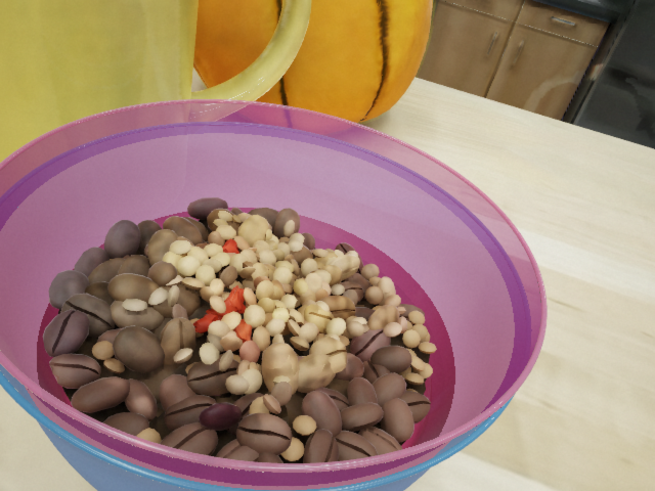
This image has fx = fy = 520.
In the depth comparison of the surface at 310,254 and the surface at 613,98, the closer one is the surface at 310,254.
In the comparison between the surface at 142,94 and the surface at 359,456, the closer to the camera is the surface at 359,456.
The camera is separated from the surface at 481,130 by 13.1 in.
From the lens, the surface at 84,326 is about 4.4 in away.
The depth at the surface at 329,286 is 5.7 in.
